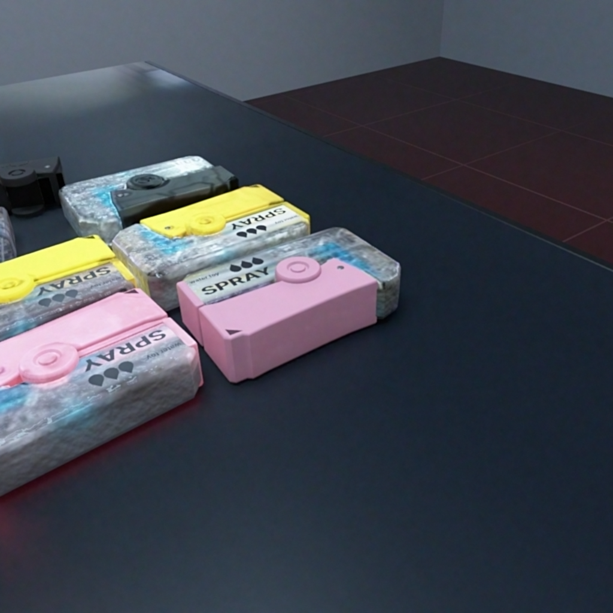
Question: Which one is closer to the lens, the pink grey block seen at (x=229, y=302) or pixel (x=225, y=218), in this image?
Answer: pink grey block seen at (x=229, y=302)

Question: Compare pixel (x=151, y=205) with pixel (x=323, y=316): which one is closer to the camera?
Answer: pixel (x=323, y=316)

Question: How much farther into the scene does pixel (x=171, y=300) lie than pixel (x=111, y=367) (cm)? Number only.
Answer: 6.1

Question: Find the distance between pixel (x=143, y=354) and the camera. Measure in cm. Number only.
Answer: 23.0

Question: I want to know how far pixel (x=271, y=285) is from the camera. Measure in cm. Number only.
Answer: 26.4

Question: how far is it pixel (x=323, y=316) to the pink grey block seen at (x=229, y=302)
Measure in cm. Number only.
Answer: 3.9

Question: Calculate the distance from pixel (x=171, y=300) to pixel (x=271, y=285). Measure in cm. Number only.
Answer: 5.2

